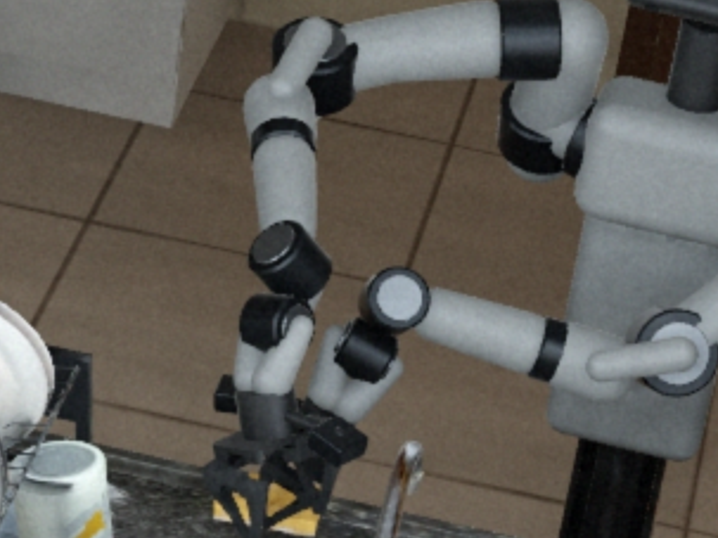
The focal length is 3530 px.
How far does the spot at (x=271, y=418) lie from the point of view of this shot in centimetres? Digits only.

332

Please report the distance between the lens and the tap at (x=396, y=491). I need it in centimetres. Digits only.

306

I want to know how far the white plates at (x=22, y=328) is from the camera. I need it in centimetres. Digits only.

331

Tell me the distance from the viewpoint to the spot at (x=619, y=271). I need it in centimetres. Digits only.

371

